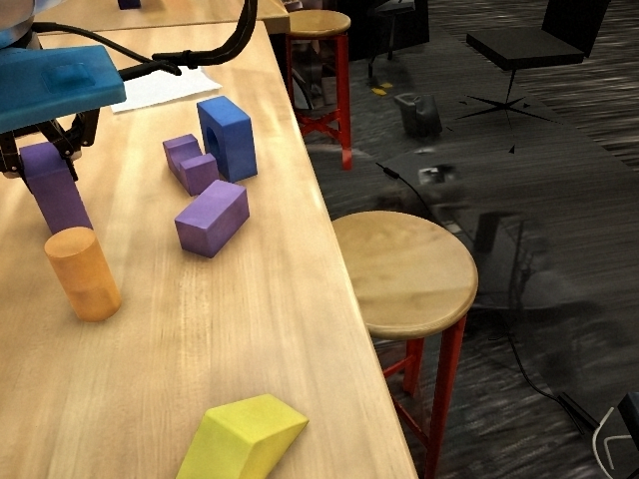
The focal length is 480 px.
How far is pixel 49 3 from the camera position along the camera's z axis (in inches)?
10.21

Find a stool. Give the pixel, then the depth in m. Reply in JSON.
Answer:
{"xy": [427, 275], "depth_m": 0.884}

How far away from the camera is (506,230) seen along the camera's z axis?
206.8 cm

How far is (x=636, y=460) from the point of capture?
1297 mm

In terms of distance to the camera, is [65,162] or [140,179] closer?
[65,162]

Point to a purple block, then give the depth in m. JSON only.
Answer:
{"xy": [215, 226], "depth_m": 0.460}

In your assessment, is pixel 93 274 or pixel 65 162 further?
pixel 65 162

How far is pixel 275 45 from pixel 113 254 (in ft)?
2.695

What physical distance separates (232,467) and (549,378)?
1478 mm

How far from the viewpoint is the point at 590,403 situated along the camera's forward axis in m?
1.430

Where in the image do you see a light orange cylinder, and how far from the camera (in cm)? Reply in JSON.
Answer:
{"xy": [94, 274], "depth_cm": 38.4}

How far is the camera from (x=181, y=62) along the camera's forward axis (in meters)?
0.359

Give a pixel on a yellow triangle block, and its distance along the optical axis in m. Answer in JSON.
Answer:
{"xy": [261, 444], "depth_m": 0.282}

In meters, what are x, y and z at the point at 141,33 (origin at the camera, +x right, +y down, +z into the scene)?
(-0.381, -0.440, 1.018)

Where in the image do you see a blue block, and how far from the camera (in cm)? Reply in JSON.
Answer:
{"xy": [219, 121], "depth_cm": 53.0}

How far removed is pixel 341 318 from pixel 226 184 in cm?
19.6

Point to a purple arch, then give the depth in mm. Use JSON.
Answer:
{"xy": [183, 150], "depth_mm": 574}

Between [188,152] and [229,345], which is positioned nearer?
[229,345]

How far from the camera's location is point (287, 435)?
0.313 metres

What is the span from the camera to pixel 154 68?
359 mm

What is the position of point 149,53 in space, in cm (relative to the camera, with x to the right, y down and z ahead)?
(-33.0, -36.1, 92.3)

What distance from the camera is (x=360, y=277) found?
2.892 ft

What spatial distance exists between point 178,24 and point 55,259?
0.855 metres
